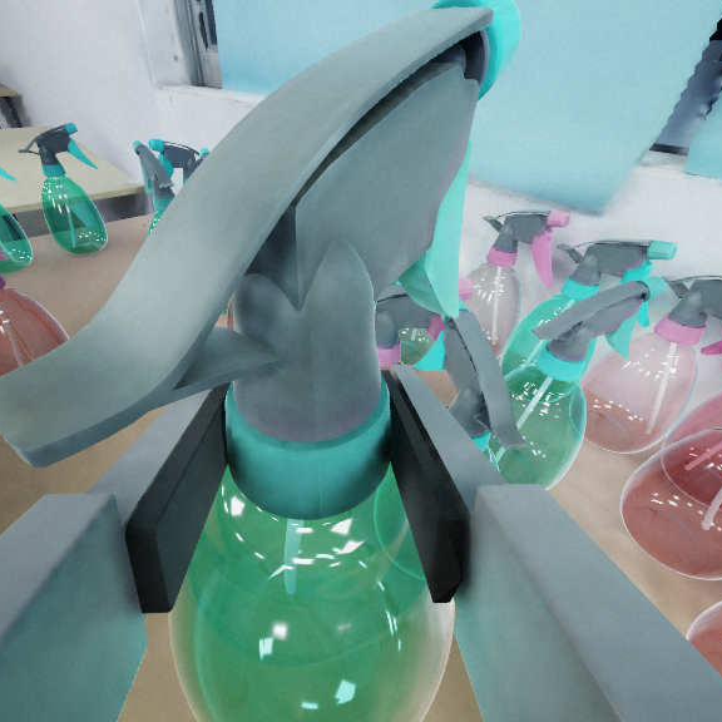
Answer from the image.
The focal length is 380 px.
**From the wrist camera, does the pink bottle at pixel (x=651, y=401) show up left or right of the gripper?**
right

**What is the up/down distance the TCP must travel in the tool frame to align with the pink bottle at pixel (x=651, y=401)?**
4.3 inches down

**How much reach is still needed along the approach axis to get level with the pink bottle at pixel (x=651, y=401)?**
~8.1 inches

